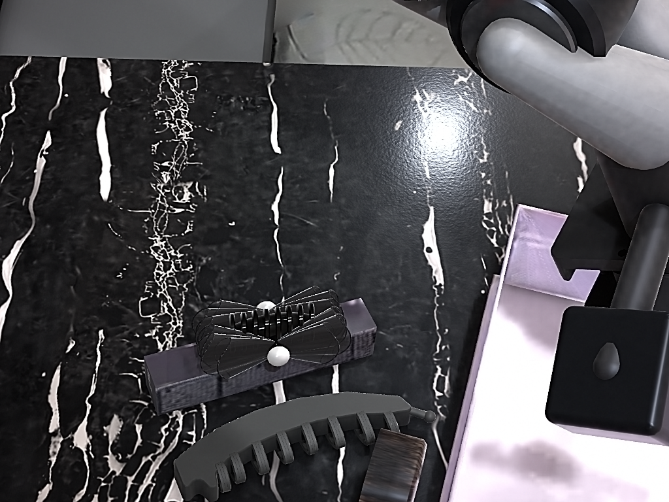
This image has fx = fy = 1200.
[request] So how far away from us is the dark grey hair clip at pixel (232, 444) in this picture?
[reply] 55 centimeters.
[request] Please tell me the depth of the spot at pixel (338, 359) as seen from the camera.
[reply] 60 centimeters.
[request] I'd like the distance from the camera to the spot at pixel (567, 23).
[reply] 39 centimeters.
[request] Depth to the spot at pixel (29, 21), please.
[reply] 122 centimeters.
[request] Is the spot at pixel (302, 416) farther from the camera than the spot at pixel (579, 129), or is it the other way around?
[reply] The spot at pixel (302, 416).
[request] what is distance of the spot at pixel (61, 51) to the camera
[reply] 119 centimeters.
